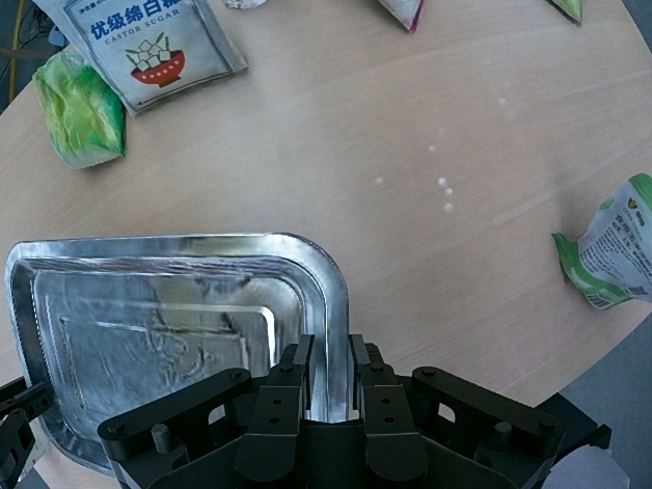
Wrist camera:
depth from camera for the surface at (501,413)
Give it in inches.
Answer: 2.8 inches
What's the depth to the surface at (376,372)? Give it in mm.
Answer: 106 millimetres
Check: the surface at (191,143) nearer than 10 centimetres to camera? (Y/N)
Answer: N
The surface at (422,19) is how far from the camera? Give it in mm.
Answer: 269 millimetres
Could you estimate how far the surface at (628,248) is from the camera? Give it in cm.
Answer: 17.9 centimetres
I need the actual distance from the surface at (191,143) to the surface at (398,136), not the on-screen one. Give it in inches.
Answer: 7.9 inches
